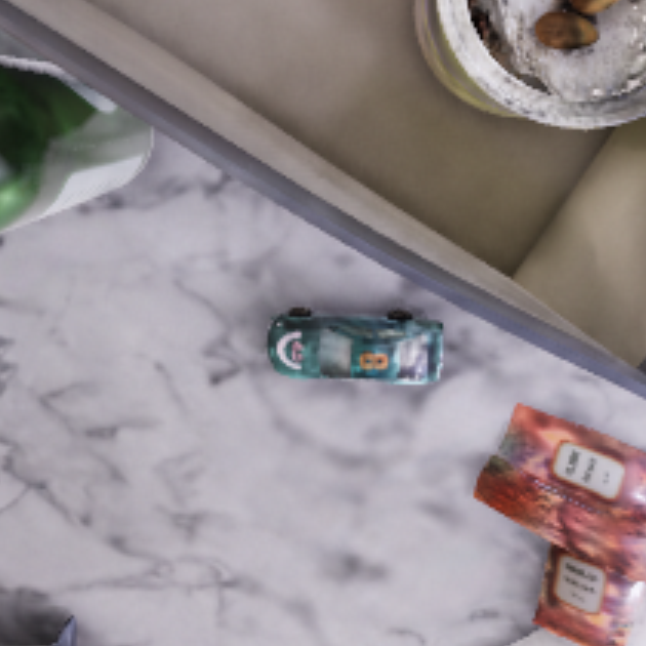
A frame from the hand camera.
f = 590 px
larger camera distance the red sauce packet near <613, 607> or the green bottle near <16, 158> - The red sauce packet
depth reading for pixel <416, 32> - 20.2 centimeters
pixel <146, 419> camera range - 27.3 centimeters
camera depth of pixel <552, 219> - 23.1 centimeters
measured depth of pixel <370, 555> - 29.4 centimeters
